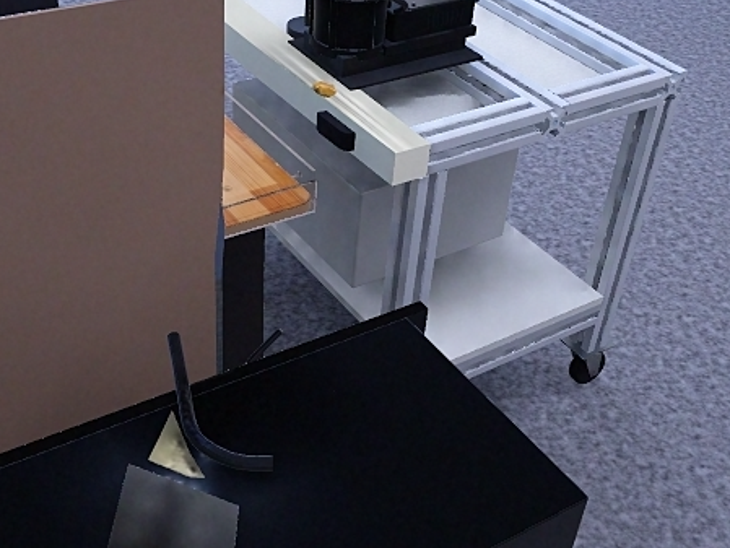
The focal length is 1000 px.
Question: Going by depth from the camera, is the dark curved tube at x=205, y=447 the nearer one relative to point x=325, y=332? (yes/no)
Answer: yes

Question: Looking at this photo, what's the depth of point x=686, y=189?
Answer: 204 centimeters

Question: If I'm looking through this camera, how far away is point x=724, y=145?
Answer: 220 centimeters

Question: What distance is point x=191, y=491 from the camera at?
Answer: 62 centimeters

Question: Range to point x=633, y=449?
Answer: 145 centimeters

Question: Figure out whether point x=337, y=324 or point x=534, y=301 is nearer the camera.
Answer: point x=534, y=301

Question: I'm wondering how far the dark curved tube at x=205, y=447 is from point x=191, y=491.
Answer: 3 centimeters

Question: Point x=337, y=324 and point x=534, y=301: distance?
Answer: 36 centimeters

